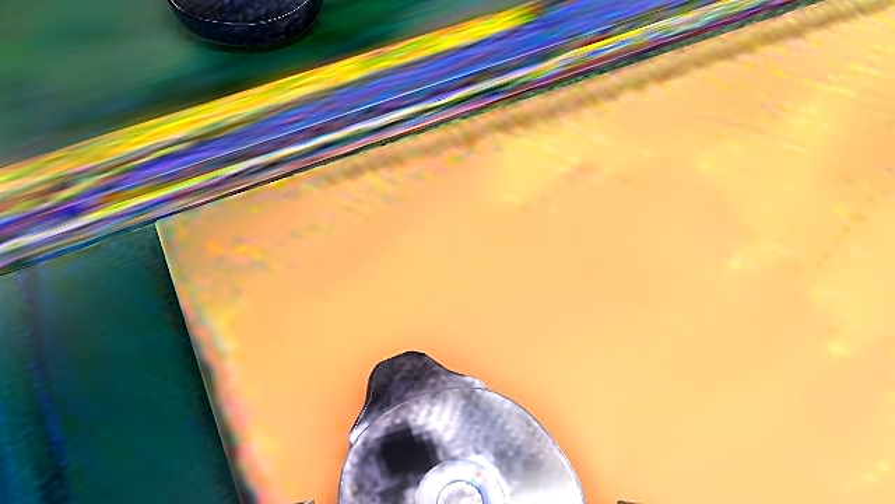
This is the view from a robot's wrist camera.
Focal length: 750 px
Query: in gripper-cam coordinates, is the spot at x=863, y=324 an up move or a down move? Answer in a sentence.
Result: As shown by the wrist cam, the gripper reaches the spot at x=863, y=324 in aim by moving up.
Query: Under 4 in from my fingertips to the spot at x=547, y=53? Answer yes or no.
Result: no
Query: Which way and how far, on each of its three axes, should the hand travel to reach the spot at x=105, y=214 in inches? Roughly is fine. Answer in a sentence.
Result: For the tool tip to get to the spot at x=105, y=214, move it 5 in left, 4 in up and 2 in forward.
Query: State whether the spot at x=863, y=324 appears left or right of the gripper. Answer in a sentence.
Result: Relative to the end effector, the spot at x=863, y=324 falls on the right.
Query: Quick one: depth of the spot at x=863, y=324 in inches? Roughly is fine. Answer in a sentence.
Result: Along the camera's viewing axis, the spot at x=863, y=324 is 10 in out.
